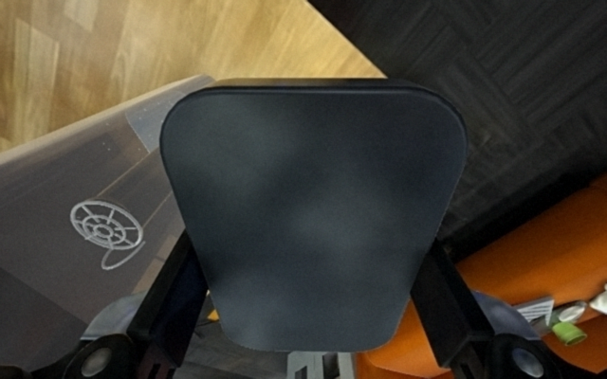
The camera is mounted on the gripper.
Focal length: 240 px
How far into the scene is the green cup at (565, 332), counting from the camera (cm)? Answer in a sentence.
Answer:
The z-distance from the camera to the green cup at (565, 332) is 110.7 cm.
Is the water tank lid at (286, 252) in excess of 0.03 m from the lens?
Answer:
yes
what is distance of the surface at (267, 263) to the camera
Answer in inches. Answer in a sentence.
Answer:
Along the camera's viewing axis, the surface at (267, 263) is 3.2 in out.
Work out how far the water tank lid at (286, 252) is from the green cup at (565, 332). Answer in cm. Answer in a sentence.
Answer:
distance from the water tank lid at (286, 252) to the green cup at (565, 332) is roughly 172.9 cm
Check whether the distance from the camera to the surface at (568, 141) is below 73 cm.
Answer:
no
